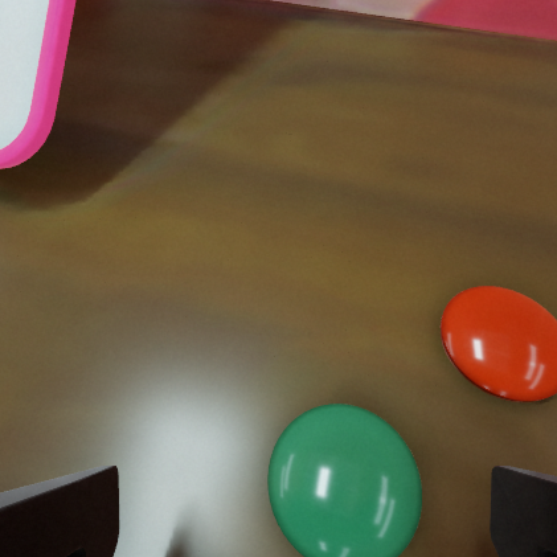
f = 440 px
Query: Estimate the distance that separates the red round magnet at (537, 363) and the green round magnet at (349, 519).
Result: 2.8 inches
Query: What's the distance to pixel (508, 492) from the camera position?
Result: 3.1 inches
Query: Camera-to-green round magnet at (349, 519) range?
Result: 4.2 inches
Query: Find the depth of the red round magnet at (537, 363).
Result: 5.1 inches
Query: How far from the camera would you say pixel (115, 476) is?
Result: 3.2 inches
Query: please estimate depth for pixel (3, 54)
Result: 5.9 inches
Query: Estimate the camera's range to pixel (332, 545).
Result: 4.1 inches
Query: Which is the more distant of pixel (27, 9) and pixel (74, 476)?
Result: pixel (27, 9)
